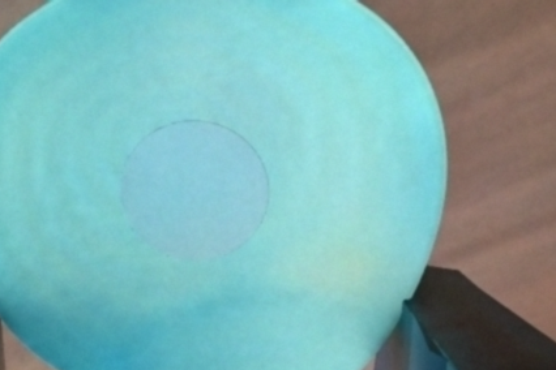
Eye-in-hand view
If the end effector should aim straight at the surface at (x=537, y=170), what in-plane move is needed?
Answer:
Right: 0.069 m and up: 0.011 m
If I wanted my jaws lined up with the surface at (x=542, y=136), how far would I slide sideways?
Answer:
Right: 0.069 m
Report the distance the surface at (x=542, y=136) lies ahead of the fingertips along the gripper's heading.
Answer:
0.059 m
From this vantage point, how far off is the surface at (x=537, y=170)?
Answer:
0.194 m
